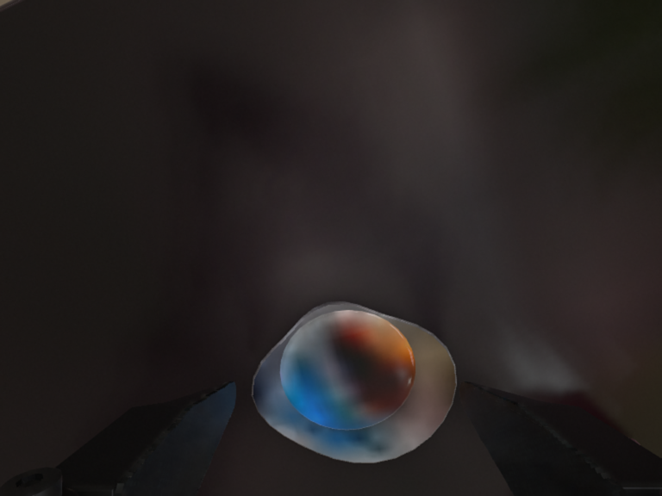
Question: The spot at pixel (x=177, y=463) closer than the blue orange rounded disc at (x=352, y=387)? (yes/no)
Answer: yes

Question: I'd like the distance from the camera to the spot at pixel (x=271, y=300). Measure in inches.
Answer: approx. 4.5 in

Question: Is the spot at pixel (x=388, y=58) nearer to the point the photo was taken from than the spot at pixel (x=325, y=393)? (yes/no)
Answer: yes

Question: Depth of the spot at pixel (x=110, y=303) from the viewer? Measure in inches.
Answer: approx. 4.5 in

